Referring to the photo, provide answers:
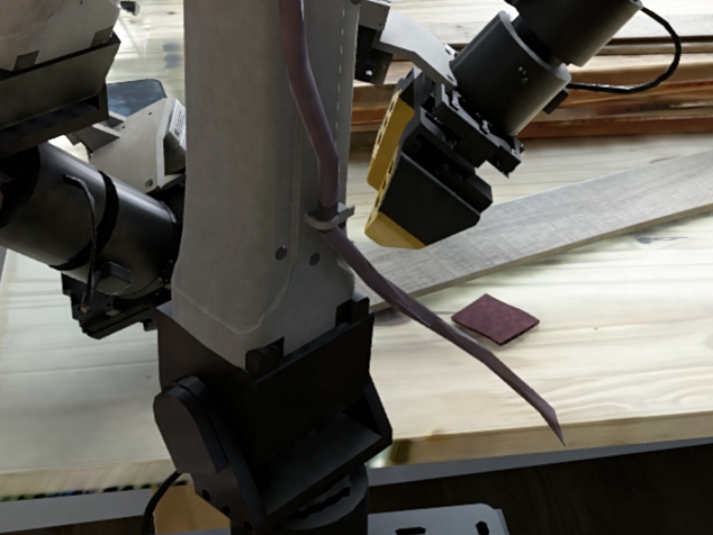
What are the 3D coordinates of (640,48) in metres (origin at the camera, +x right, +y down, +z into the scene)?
(0.220, -0.169, 0.950)

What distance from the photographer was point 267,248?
1.504ft

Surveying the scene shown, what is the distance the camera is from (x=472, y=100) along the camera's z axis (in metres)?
0.694

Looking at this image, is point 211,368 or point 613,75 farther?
point 613,75

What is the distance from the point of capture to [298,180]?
0.448 meters

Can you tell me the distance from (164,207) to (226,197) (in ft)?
0.763

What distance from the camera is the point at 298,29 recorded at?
366 mm

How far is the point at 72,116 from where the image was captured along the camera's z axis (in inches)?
23.70

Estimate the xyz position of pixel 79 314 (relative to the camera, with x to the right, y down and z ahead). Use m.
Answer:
(-0.154, 0.026, 0.691)

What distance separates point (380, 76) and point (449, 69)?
0.130 ft

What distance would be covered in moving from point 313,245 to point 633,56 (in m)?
0.555

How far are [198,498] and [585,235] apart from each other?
31.0cm

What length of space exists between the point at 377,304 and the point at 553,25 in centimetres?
20.9

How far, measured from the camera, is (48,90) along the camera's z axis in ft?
1.856

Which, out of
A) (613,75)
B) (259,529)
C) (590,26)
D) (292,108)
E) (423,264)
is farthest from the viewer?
(613,75)

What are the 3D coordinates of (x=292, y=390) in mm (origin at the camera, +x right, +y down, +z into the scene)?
(-25, 49, 499)

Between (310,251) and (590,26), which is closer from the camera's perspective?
(310,251)

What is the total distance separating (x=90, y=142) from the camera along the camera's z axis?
726 mm

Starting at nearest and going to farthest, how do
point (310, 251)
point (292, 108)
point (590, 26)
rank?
point (292, 108) < point (310, 251) < point (590, 26)

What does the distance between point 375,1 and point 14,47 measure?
214 mm

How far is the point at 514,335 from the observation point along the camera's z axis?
0.751 m

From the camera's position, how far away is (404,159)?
0.681 meters

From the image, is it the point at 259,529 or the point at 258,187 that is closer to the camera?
the point at 258,187
